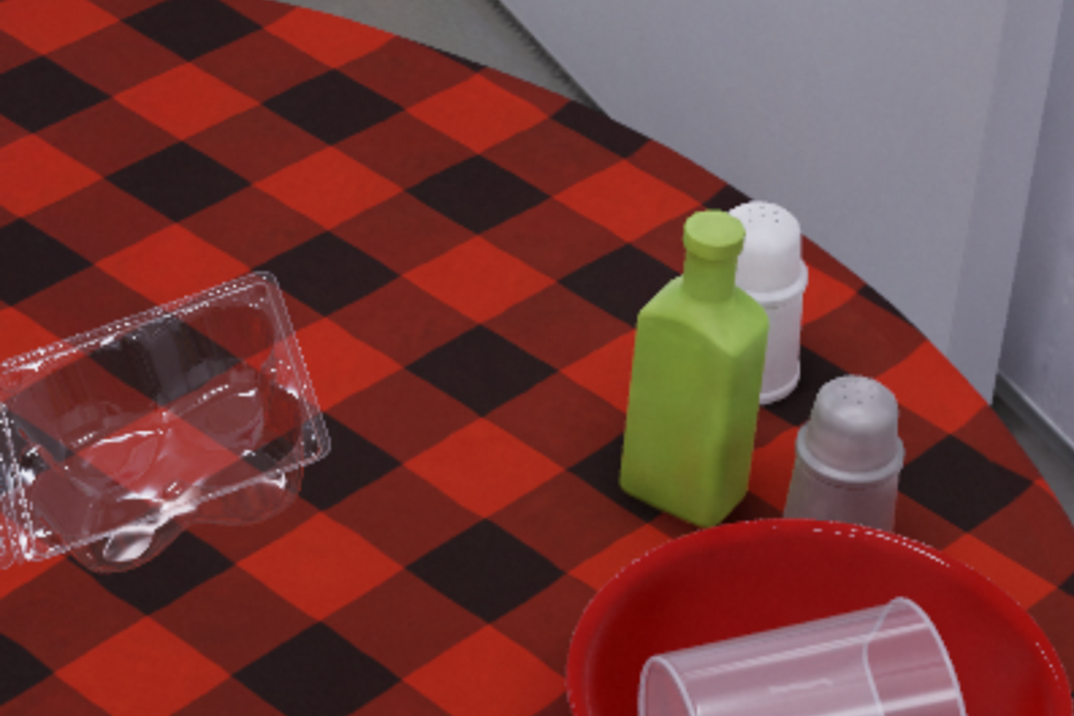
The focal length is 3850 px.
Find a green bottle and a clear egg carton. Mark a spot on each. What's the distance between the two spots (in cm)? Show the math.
Green bottle: at (665, 459), depth ≈ 137.1 cm
Clear egg carton: at (134, 386), depth ≈ 137.0 cm
Offset across the image ≈ 19.1 cm
Depth offset = 137.1 - 137.0 = 0.1 cm
Straight-line distance = √(offset across the image² + depth offset²) = √(19.1² + 0.1²) = 19.1 cm
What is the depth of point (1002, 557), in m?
1.389
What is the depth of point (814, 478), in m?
1.343
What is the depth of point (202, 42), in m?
1.595
